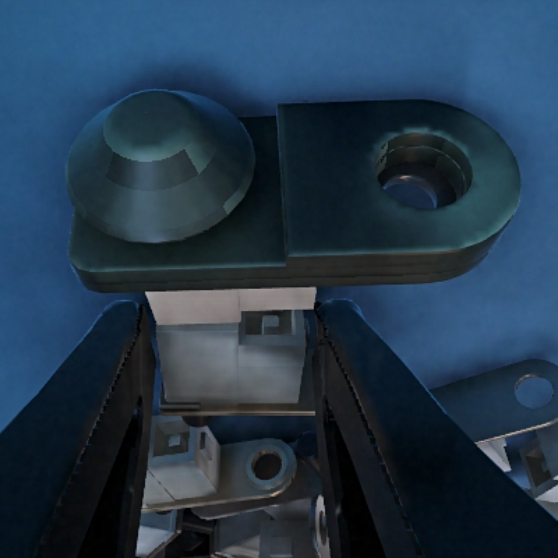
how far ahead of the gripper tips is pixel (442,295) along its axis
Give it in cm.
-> 0.6 cm
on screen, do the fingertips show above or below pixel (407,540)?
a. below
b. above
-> b. above
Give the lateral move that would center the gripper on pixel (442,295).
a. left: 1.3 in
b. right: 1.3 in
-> b. right: 1.3 in
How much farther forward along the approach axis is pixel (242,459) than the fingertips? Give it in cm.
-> 0.6 cm
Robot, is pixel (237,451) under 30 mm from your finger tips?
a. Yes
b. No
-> b. No
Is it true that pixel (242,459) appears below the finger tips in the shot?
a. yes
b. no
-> a. yes
